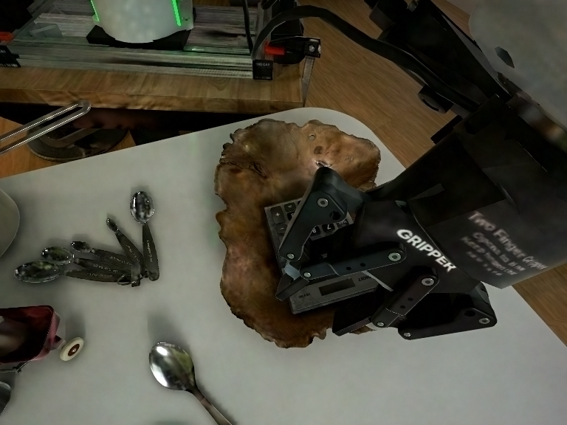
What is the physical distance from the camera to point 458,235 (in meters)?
0.116

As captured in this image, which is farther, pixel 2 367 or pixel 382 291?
pixel 2 367

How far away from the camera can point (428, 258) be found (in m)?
0.154

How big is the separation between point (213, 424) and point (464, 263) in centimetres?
26.4

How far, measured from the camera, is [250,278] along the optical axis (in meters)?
0.307

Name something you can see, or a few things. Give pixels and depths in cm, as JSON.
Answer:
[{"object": "teaspoon", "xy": [179, 368], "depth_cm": 28.2}, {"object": "red toy wagon", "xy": [44, 325], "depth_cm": 27.7}, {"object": "silver measuring spoons", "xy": [105, 272], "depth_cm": 33.1}]

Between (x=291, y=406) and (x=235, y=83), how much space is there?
52.1 centimetres

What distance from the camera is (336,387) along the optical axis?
0.923 feet

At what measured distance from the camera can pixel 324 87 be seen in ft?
6.089

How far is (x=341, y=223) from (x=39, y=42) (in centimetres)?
63.3

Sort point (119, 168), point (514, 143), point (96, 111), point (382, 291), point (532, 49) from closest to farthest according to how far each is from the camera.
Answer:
point (532, 49) < point (514, 143) < point (382, 291) < point (119, 168) < point (96, 111)

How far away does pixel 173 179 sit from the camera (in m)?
0.420

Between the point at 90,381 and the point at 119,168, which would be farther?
the point at 119,168

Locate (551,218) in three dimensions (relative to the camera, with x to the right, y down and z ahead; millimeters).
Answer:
(93, 2, 98)

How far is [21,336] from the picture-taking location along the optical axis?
0.842ft

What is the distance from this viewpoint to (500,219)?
0.106 metres

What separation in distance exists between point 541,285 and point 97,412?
1.502 metres

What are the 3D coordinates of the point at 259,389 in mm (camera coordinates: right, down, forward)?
(-24, 173, 278)
